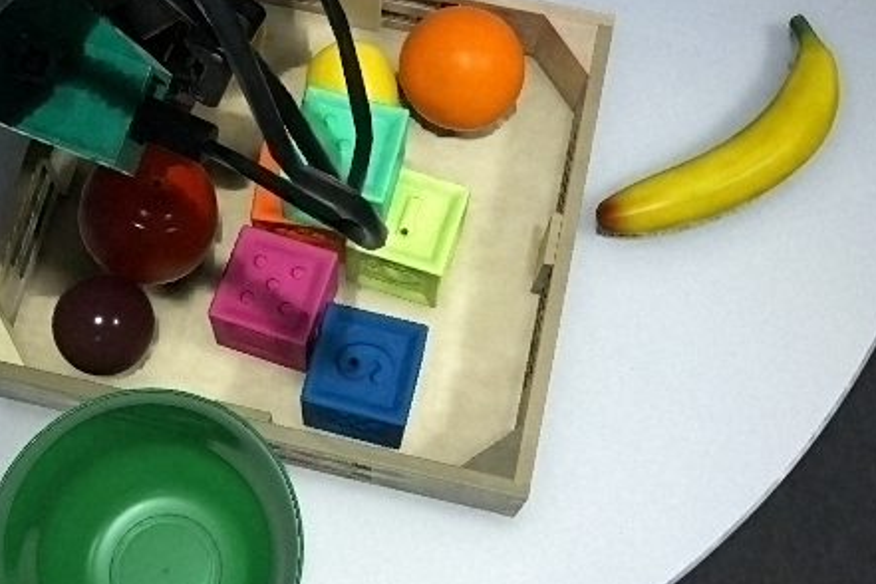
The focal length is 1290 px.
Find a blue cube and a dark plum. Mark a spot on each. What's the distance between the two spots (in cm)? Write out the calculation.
Blue cube: at (366, 386), depth ≈ 65.3 cm
Dark plum: at (94, 330), depth ≈ 66.7 cm
Difference in the image plane ≈ 14.3 cm
Depth difference = 66.7 - 65.3 = 1.4 cm
Total distance = sqrt(difference in the image plane^2 + depth difference^2) = sqrt(14.3^2 + 1.4^2) = 14.4 cm
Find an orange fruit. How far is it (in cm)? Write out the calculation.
Position in the image: (451, 74)
Opposite edges: (461, 5), (461, 131)
Span in pixels = 131 - 5 = 126 px
Real span ≈ 6.9 cm
Distance = focal length * real span / span in pixels = 1290 * 6.9 / 126 = 70.6 cm
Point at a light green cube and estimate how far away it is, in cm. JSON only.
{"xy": [436, 201], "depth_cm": 68.9}
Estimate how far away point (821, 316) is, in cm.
71.8
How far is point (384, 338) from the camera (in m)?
0.662
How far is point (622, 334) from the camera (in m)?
0.717
